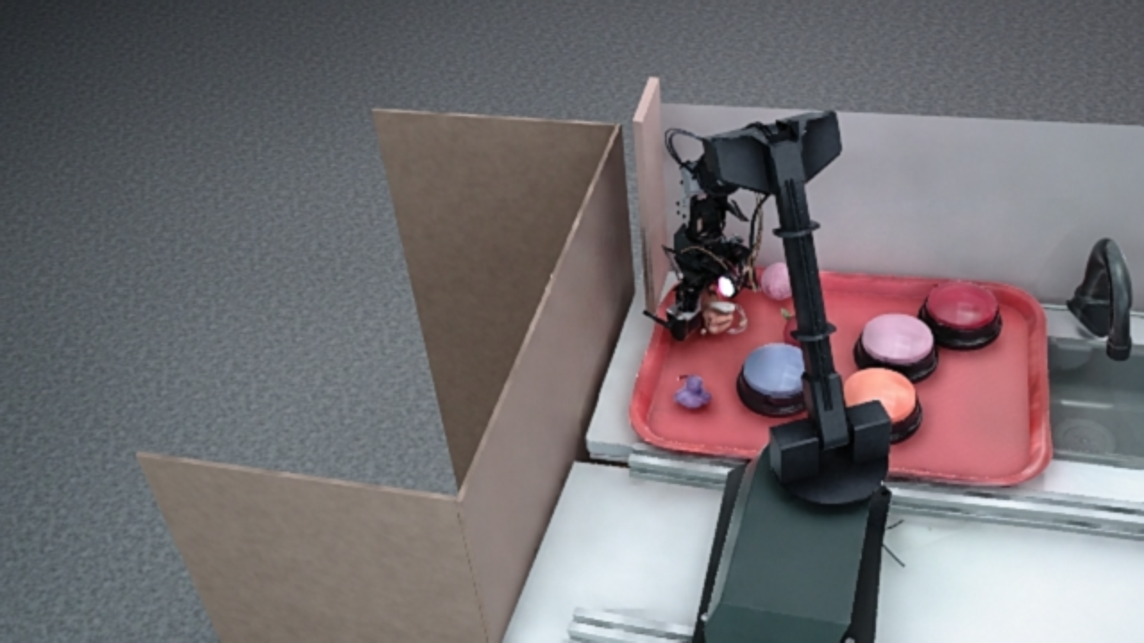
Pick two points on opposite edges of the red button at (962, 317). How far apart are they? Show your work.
Actual span ~ 8.3 cm
Endpoints: (940, 285), (984, 348)
Span in pixels = sqrt((984 - 940)**2 + (348 - 285)**2) = 77 px
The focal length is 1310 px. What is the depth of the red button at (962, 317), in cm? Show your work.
Depth = focal length * actual span / span in pixels = 1310 * 8.3 / 77 = 141.2 cm
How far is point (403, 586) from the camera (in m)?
1.154
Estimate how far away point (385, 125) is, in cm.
153.6
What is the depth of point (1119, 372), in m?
1.403
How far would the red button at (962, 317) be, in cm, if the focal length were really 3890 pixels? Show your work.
Depth = focal length * actual span / span in pixels = 3890 * 8.3 / 77 = 419.3 cm
